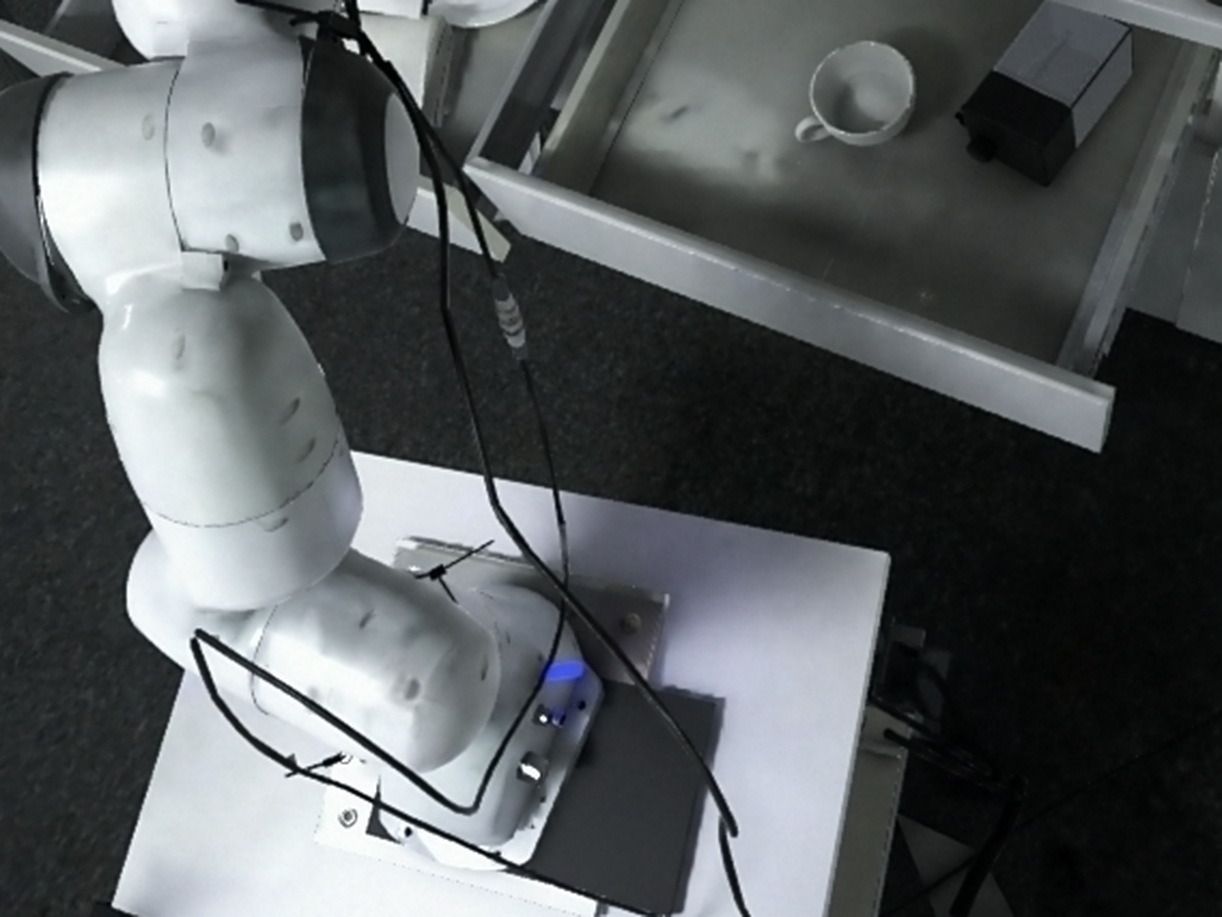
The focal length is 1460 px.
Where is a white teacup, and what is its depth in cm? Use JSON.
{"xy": [868, 106], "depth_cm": 139.2}
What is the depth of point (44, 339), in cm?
235.2
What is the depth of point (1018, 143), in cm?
128.1
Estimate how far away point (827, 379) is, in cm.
204.0
